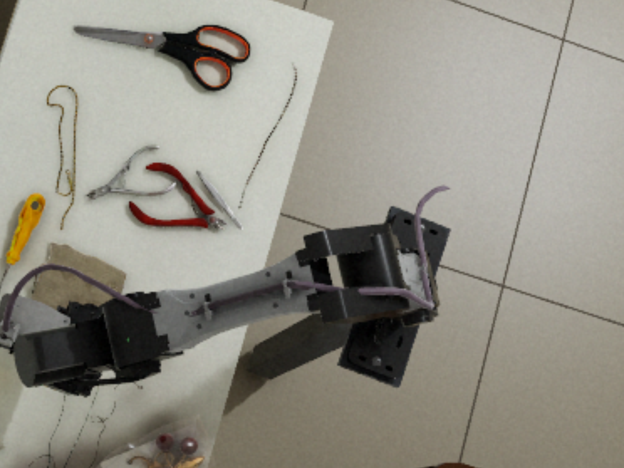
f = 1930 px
Question: Say whether the yellow handled screwdriver at pixel x=31, y=220 sits closer to the lens than point x=282, y=267 does. Write 1 for yes and 0 for no.
Answer: 0

Question: For this image, is the red handled pliers at pixel x=176, y=173 less than 1 metre away from the camera? Write 1 for yes and 0 for no.
Answer: 0

Question: whats closer to the camera point x=478, y=349 or point x=358, y=277
Use a full sentence.
Answer: The nearer to the camera, of point x=478, y=349 and point x=358, y=277, is point x=358, y=277.

Question: How far are the clear packet at pixel x=160, y=455 and the red handled pliers at pixel x=176, y=173 from each other? Use a full sentence.
Answer: The real-world distance between the clear packet at pixel x=160, y=455 and the red handled pliers at pixel x=176, y=173 is approximately 0.34 metres.

Question: Which of point x=26, y=9 or point x=79, y=327 is the shorter distance from the camera? Use a full sentence.
Answer: From the camera's viewpoint, the closer of point x=26, y=9 and point x=79, y=327 is point x=79, y=327.

Question: what is distance between the yellow handled screwdriver at pixel x=31, y=220 and point x=79, y=327
Use a full sentence.
Answer: Taking depth into account, the yellow handled screwdriver at pixel x=31, y=220 and point x=79, y=327 are 0.28 metres apart.

